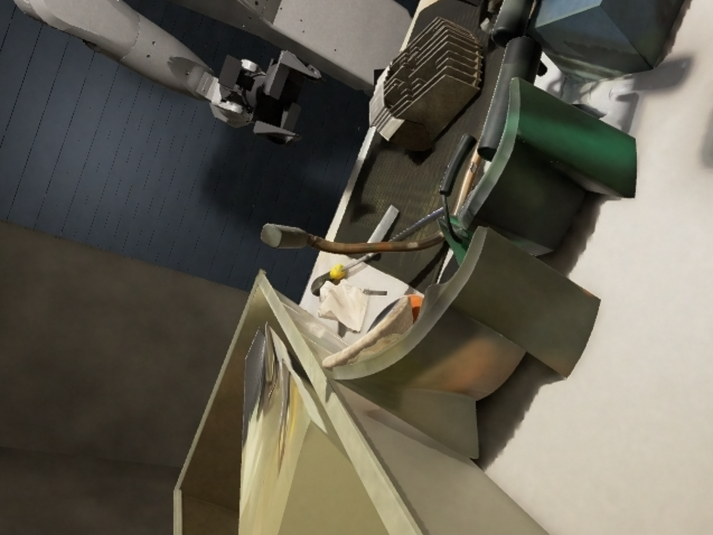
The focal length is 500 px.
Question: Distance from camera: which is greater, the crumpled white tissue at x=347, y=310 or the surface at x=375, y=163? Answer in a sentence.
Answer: Checking the crumpled white tissue at x=347, y=310 against the surface at x=375, y=163, the farther from the camera turns out to be the surface at x=375, y=163.

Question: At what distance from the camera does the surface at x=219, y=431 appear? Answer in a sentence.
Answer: The camera is separated from the surface at x=219, y=431 by 951 mm.

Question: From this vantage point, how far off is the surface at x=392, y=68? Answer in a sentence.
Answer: Measured from the camera, the surface at x=392, y=68 is 858 mm away.

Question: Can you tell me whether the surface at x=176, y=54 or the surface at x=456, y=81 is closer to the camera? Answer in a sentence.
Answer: Of the surface at x=176, y=54 and the surface at x=456, y=81, nearest the camera position is the surface at x=456, y=81.

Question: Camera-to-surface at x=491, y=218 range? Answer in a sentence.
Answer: The camera is separated from the surface at x=491, y=218 by 467 mm.

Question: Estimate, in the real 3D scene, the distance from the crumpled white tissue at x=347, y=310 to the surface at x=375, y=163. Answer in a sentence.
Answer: The distance of the crumpled white tissue at x=347, y=310 from the surface at x=375, y=163 is about 315 mm.

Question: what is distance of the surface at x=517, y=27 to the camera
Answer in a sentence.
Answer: The distance from the camera to the surface at x=517, y=27 is 519 mm.

